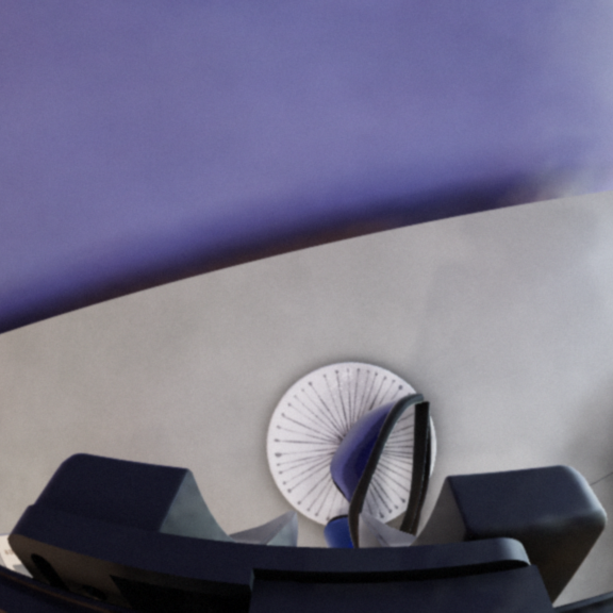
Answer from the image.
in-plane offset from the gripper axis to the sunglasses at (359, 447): right by 1.5 centimeters, then down by 2.3 centimeters
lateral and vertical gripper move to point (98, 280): left by 18.5 centimeters, then up by 4.4 centimeters
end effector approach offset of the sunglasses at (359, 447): 6.9 centimeters
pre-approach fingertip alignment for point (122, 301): left by 15.1 centimeters, then up by 3.4 centimeters
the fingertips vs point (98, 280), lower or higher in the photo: lower
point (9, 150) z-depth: 14.0 centimeters
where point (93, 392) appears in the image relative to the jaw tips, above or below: above
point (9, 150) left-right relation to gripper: left
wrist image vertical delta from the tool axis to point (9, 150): up by 14.7 centimeters
